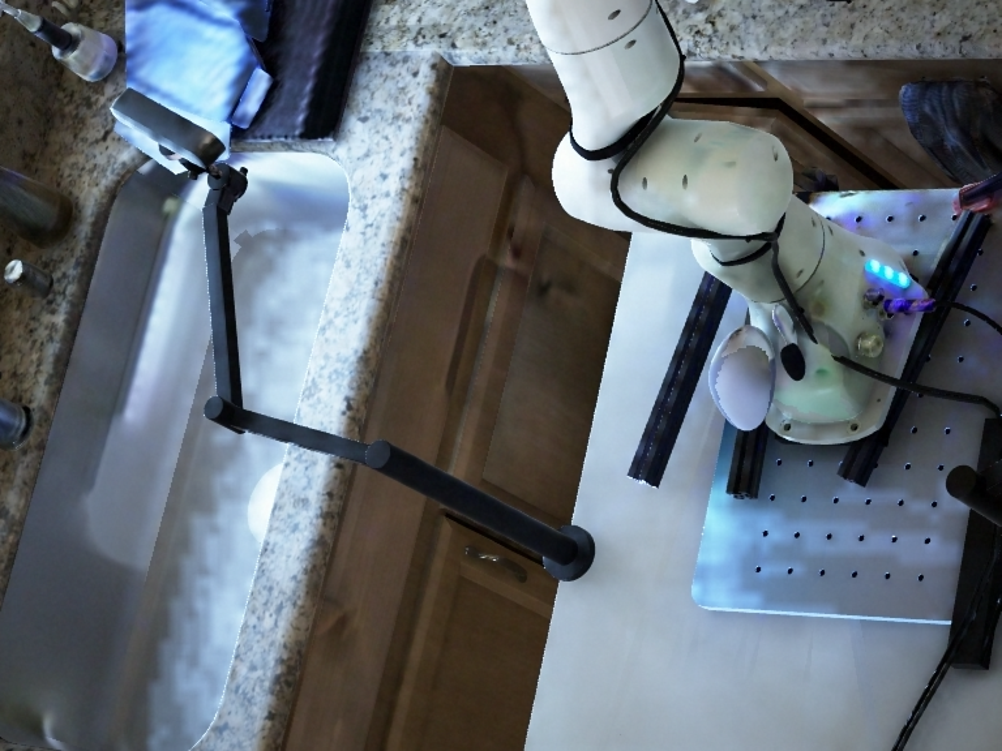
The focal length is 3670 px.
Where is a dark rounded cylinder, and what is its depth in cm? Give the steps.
Pixel: (33, 211)
Edges: (17, 234), (43, 182)
Span in pixels = √((43 - 17)² + (234 - 182)²) = 58 px
Real span ≈ 7.1 cm
Depth = focal length × real span / span in pixels = 3670 × 7.1 / 58 = 449.3 cm
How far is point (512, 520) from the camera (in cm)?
378.5
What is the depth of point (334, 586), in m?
4.170
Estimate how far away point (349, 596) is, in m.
4.186
